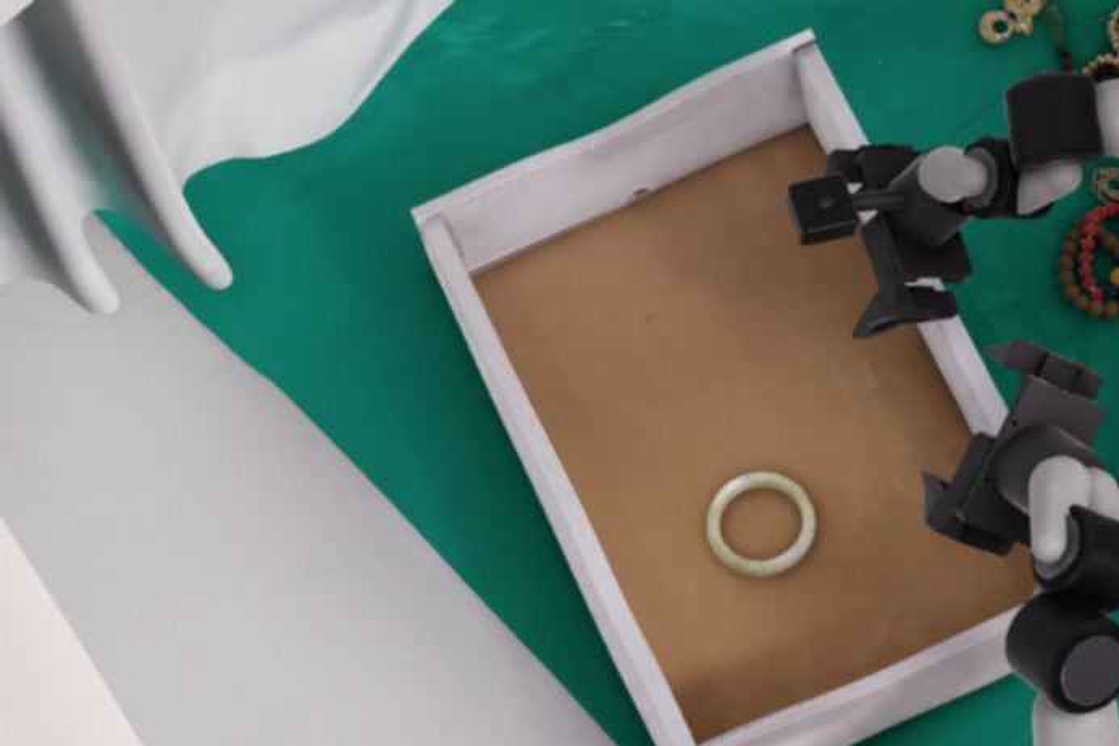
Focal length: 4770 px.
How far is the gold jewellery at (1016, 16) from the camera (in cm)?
377.3
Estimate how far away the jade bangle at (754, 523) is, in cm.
353.3
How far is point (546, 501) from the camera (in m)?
3.521
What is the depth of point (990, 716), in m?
3.484
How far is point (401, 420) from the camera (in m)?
3.617
